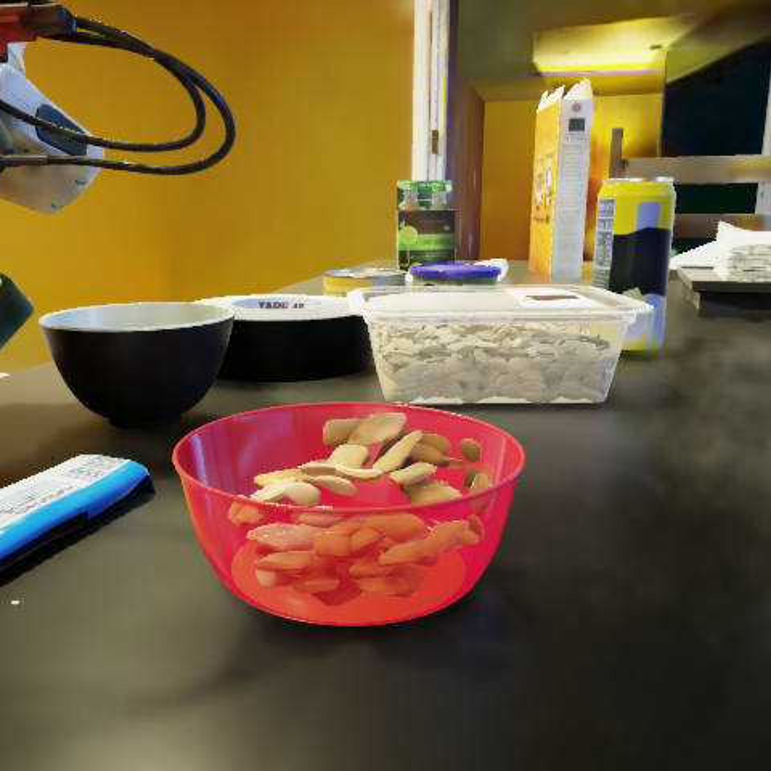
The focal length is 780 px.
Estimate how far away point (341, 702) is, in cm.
20.7
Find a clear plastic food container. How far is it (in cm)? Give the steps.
Pixel: (529, 341)
Opposite edges: (371, 343), (622, 343)
Apparent size = 622 - 371 = 251 px
True size ~ 15.7 cm
Depth = focal length * true size / apparent size = 780 * 15.7 / 251 = 48.8 cm
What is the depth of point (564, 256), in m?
1.305
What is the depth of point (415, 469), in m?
0.275
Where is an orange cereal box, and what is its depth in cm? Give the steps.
Pixel: (567, 206)
Opposite edges: (553, 279), (565, 95)
Apparent size = sqrt((565 - 553)**2 + (279 - 95)**2) = 184 px
True size ~ 29.3 cm
Depth = focal length * true size / apparent size = 780 * 29.3 / 184 = 124.2 cm
